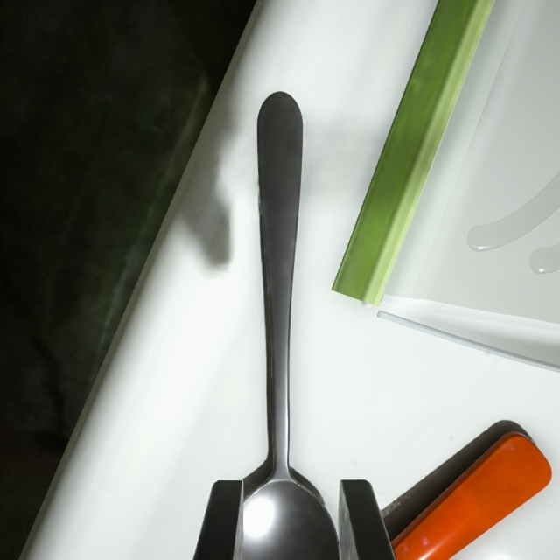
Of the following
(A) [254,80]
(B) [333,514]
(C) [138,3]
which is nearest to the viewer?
(A) [254,80]

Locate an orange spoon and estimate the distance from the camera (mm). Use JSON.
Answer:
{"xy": [487, 501], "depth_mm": 184}

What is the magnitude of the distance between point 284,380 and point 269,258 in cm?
4.0

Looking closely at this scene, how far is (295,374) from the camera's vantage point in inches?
7.32

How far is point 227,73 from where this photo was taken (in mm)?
179

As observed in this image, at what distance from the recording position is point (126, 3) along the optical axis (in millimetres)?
1058

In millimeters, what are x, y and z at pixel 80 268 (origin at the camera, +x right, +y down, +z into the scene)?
(-403, -24, 1125)

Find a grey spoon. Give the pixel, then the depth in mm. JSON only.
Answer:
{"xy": [300, 524], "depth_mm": 190}

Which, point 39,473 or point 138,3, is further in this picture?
point 39,473

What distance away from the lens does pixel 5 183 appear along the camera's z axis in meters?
1.101

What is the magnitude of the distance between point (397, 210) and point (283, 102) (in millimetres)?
49

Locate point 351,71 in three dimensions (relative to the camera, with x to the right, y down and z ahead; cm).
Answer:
(2.2, -6.5, 17.4)

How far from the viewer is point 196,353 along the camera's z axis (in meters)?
0.184

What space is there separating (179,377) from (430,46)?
0.131 m

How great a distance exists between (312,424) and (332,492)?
0.082 feet

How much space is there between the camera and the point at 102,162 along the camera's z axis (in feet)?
3.600

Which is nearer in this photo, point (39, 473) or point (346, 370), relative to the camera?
point (346, 370)

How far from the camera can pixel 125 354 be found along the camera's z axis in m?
0.185

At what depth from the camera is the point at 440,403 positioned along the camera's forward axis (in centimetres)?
18.8
